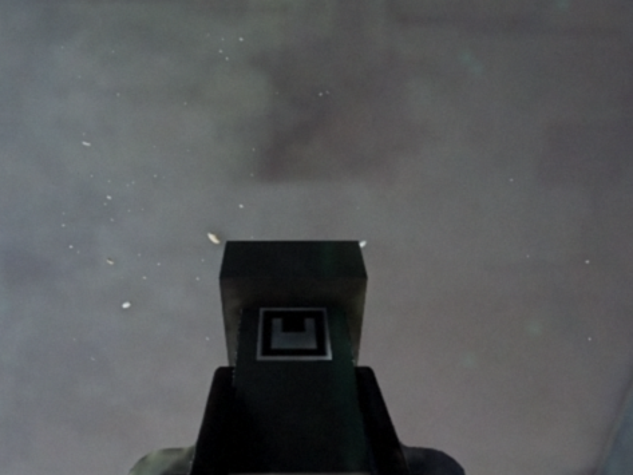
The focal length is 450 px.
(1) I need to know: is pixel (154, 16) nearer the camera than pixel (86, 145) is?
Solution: yes
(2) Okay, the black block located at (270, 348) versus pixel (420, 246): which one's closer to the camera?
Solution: black block located at (270, 348)
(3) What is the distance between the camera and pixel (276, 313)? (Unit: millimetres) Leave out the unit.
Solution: 127
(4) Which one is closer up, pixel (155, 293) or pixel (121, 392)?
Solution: pixel (155, 293)
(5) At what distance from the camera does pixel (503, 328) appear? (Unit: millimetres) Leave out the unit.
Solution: 239
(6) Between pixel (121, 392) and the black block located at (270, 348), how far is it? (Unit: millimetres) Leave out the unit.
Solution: 187
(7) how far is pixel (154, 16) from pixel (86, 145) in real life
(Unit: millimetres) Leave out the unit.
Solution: 60
